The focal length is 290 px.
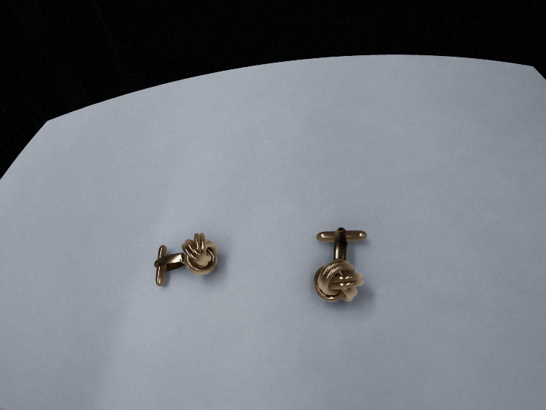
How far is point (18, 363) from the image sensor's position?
8.9 cm

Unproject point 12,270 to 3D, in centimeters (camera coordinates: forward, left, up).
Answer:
(12.9, 16.2, -4.1)

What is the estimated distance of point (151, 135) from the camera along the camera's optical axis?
6.89 inches

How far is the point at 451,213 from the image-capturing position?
0.313 feet

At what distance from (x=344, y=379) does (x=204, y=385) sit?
42 mm

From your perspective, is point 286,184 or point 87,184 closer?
point 286,184

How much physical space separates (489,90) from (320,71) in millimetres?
112

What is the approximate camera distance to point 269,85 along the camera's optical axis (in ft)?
0.59

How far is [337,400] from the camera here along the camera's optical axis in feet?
0.22

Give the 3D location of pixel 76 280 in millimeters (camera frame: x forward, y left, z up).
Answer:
(113, 92, -36)

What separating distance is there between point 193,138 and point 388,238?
0.12m

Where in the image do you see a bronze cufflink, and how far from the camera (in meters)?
[343, 285], 0.077 meters

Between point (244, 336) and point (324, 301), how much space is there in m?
0.03

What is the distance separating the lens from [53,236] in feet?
0.45

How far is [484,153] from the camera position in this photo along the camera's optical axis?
0.11 metres

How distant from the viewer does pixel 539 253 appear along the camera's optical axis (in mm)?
75

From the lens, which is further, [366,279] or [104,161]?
[104,161]

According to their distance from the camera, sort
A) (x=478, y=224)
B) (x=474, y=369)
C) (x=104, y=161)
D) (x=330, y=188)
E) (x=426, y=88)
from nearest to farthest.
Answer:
(x=474, y=369) < (x=478, y=224) < (x=330, y=188) < (x=426, y=88) < (x=104, y=161)
